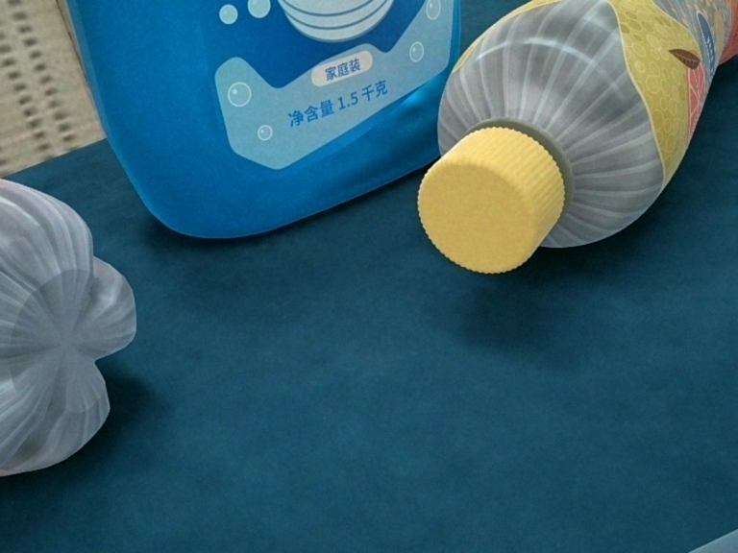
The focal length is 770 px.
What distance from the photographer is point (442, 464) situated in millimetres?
160

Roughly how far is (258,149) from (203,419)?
0.093m

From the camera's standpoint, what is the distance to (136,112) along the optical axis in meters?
0.231

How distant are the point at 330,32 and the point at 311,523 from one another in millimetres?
150

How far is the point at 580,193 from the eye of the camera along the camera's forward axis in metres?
0.193

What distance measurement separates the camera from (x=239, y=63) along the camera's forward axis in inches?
8.90

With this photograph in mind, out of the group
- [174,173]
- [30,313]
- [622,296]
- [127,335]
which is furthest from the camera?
[174,173]

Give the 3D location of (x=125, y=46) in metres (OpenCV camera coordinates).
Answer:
(-0.070, -0.066, 0.221)

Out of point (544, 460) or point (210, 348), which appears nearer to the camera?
point (544, 460)

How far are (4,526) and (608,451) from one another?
0.127 meters

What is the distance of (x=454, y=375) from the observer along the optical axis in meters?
0.183

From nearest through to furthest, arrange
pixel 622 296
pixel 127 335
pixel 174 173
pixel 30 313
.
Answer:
pixel 30 313 < pixel 127 335 < pixel 622 296 < pixel 174 173

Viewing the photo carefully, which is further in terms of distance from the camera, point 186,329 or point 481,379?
point 186,329

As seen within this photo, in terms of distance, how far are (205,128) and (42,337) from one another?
0.099m

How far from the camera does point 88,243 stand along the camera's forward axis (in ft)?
0.537

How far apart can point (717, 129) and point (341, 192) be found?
0.453ft

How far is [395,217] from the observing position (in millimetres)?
256

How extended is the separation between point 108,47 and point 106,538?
13.9 cm

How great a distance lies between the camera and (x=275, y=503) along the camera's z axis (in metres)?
0.157

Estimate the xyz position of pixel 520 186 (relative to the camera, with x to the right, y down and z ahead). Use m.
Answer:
(0.033, -0.020, 0.168)

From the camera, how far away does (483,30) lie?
1.417 feet

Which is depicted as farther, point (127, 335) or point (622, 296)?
point (622, 296)

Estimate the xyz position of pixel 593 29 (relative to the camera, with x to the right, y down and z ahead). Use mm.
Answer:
(55, -61, 188)
